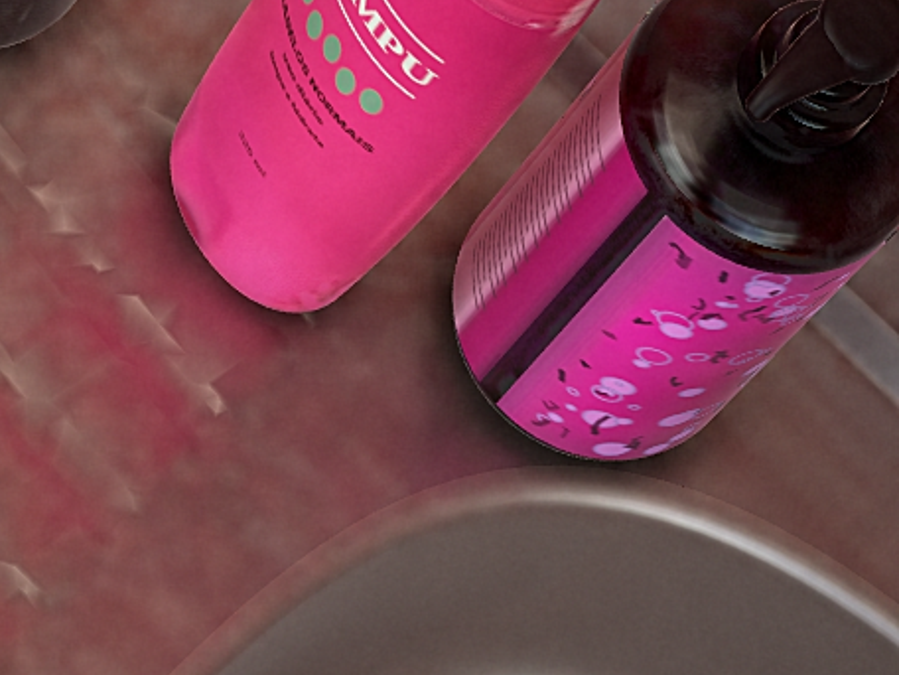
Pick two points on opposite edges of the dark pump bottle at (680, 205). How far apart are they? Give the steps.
Real size ≈ 7.0 cm
Edge pixels: (575, 100), (802, 325)
Apparent size = √((802 - 575)² + (325 - 100)²) = 320 px
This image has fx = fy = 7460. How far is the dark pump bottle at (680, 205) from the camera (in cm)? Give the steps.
Distance = focal length · real size / apparent size = 7460 · 7.0 / 320 = 163.2 cm
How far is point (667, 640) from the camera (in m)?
1.76
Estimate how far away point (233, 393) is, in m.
1.69
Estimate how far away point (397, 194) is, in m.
1.62
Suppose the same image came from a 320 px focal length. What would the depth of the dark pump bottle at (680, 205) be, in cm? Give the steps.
Distance = focal length · real size / apparent size = 320 · 7.0 / 320 = 7.0 cm
